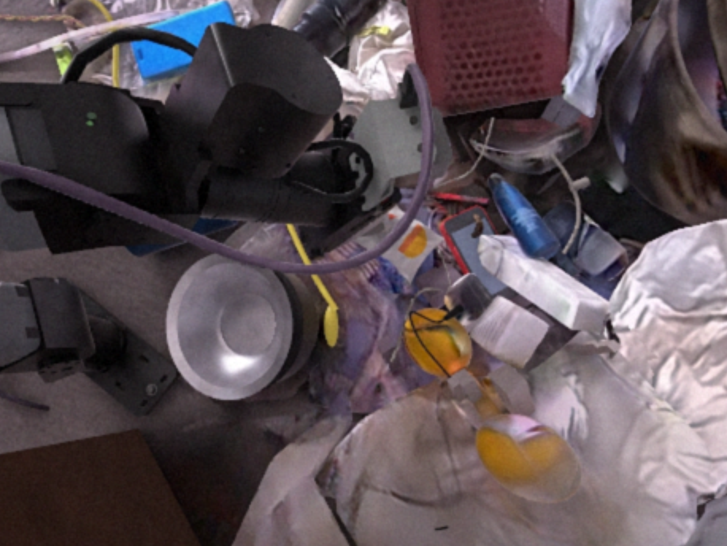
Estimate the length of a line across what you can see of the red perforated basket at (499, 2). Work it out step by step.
Real size: about 15.3 cm
Opposite edges: (413, 38), (574, 9)
Apparent size = sqrt((574 - 413)^2 + (38 - 9)^2) = 164 px
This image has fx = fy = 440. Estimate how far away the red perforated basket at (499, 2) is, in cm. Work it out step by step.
Distance = focal length * real size / apparent size = 440 * 15.3 / 164 = 41.0 cm
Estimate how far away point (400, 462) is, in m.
0.430
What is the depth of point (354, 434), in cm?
44.7
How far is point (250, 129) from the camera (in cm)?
23.1
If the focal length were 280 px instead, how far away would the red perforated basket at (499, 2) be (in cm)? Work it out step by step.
Distance = focal length * real size / apparent size = 280 * 15.3 / 164 = 26.1 cm
